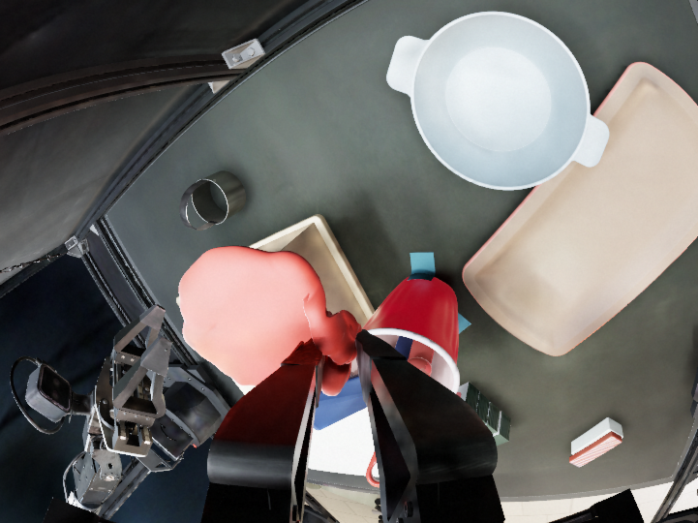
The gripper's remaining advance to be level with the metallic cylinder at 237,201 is 24.6 cm.
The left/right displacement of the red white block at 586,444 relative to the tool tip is 32.7 cm right.
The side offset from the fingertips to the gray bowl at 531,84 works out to 15.0 cm right.
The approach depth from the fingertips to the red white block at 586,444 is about 4.9 cm.
